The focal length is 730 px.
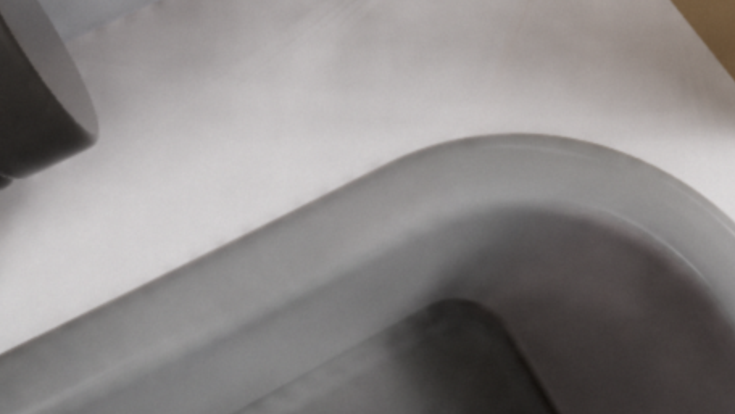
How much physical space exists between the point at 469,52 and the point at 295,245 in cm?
4.6

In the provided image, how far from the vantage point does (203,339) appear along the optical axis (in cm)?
11.0

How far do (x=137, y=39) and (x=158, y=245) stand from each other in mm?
39

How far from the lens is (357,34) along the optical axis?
129mm

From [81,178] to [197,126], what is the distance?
0.068 feet

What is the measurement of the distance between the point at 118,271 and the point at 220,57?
4.1cm

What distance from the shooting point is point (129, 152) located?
0.124 m

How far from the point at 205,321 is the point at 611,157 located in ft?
0.222

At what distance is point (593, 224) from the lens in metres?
0.114

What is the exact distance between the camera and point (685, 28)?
12.6 cm

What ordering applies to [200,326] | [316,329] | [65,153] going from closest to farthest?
[65,153] → [200,326] → [316,329]

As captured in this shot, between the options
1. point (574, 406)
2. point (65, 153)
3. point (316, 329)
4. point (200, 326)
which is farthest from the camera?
point (574, 406)

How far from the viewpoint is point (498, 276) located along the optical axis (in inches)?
5.93

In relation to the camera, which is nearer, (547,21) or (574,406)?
(547,21)

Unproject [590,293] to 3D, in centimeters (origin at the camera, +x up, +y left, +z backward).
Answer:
(-1.6, -4.1, -13.4)

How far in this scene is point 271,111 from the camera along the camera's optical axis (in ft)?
0.409

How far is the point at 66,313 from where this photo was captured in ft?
0.380

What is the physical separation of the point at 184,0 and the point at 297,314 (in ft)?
0.198

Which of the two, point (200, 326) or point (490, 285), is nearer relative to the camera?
point (200, 326)

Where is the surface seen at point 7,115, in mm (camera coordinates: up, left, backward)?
(10, 37, -76)

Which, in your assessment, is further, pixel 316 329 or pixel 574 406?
pixel 574 406

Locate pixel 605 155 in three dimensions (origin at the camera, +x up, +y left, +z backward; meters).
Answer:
(0.008, -0.038, -0.114)

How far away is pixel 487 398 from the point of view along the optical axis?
0.171 meters
